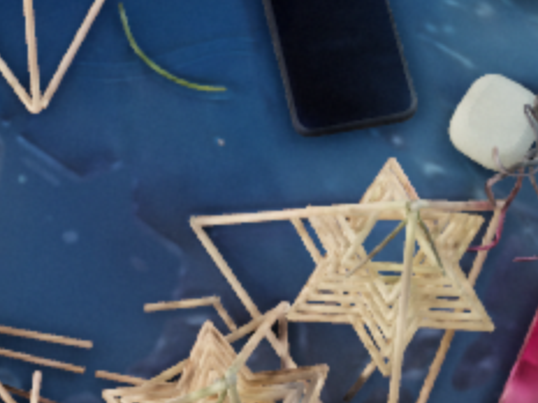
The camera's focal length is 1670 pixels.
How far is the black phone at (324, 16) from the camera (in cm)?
113.6
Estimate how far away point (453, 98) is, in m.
1.102
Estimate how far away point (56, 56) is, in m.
1.103
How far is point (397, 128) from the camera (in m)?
1.090
